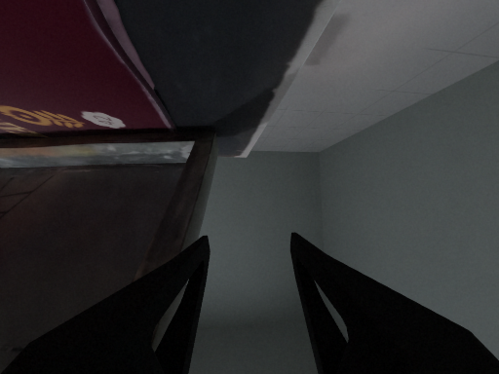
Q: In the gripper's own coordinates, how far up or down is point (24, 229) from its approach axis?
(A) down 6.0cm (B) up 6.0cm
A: (A)
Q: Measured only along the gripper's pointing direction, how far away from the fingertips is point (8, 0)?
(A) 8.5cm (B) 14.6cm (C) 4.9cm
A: (C)
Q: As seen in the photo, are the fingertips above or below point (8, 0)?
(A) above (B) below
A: (B)
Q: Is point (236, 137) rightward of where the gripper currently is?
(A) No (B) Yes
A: (A)
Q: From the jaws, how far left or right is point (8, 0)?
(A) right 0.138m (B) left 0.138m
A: (B)
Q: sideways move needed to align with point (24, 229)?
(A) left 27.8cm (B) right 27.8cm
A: (A)
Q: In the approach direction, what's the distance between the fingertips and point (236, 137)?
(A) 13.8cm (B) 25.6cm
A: (B)
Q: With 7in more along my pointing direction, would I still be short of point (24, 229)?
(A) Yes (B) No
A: (B)
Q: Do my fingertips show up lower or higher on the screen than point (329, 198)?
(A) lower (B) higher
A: (A)
